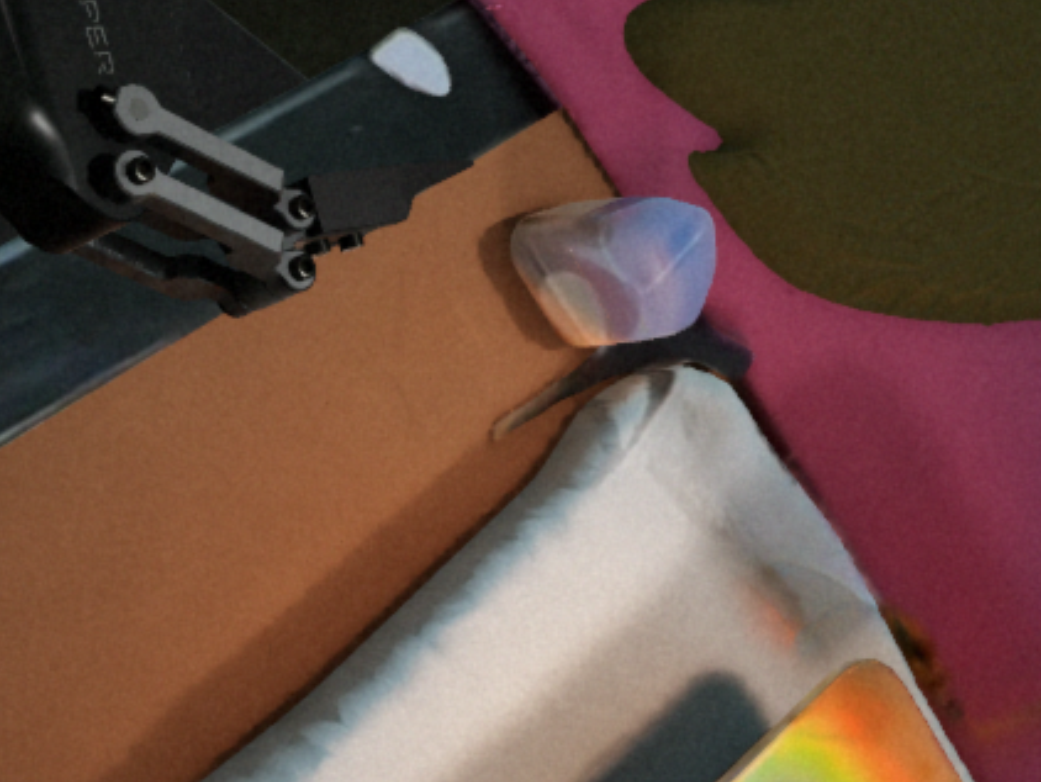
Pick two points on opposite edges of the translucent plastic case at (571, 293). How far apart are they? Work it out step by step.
Physical span ≈ 5.2 cm
Edges: (564, 205), (576, 345)
Span in pixels = √((576 − 564)² + (345 − 205)²) = 141 px
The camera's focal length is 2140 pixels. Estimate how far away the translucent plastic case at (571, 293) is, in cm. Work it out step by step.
Distance from the camera = focal length × physical span / span in pixels = 2140 × 5.2 / 141 = 78.9 cm
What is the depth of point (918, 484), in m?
0.857
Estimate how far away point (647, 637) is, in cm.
73.8
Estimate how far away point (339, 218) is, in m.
0.457
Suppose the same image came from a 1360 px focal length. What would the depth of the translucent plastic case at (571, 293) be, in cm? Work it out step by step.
Distance from the camera = focal length × physical span / span in pixels = 1360 × 5.2 / 141 = 50.2 cm
